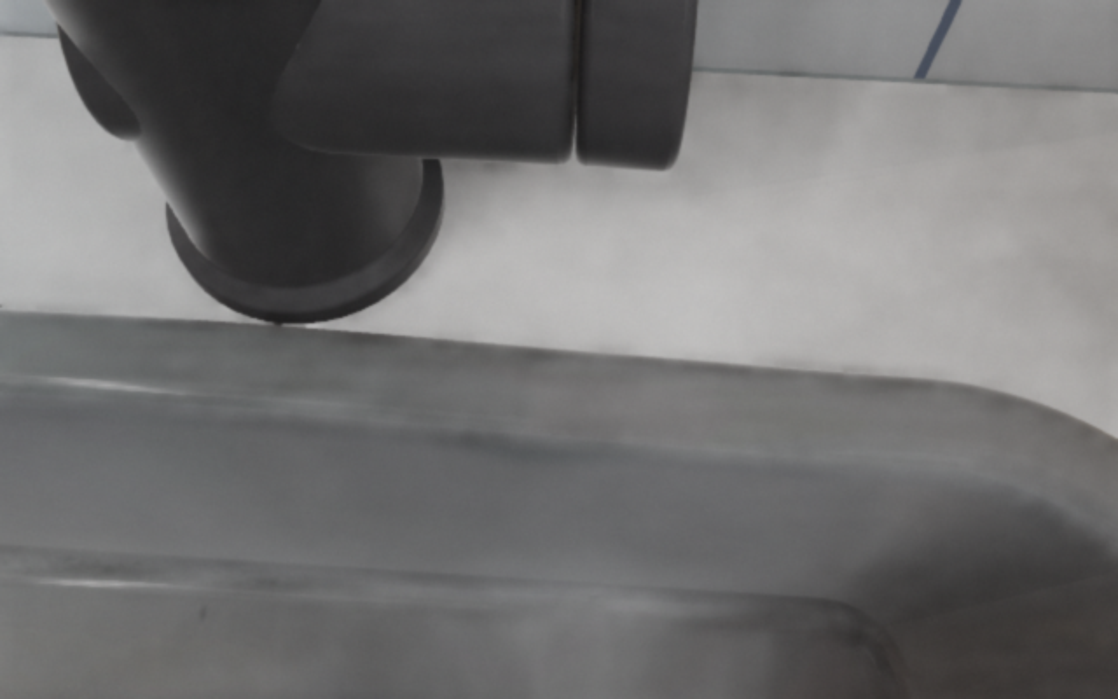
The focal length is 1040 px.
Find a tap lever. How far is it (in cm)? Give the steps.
Location: (617, 133)
Edge pixels: (578, 80), (689, 86)
Size in pixels = sqrt((689 - 578)^2 + (86 - 80)^2) = 111 px
Real size: about 1.0 cm
Distance from the camera = focal length * real size / size in pixels = 1040 * 1.0 / 111 = 9.4 cm
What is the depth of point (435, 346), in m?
0.128
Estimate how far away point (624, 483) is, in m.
0.133
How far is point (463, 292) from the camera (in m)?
0.137
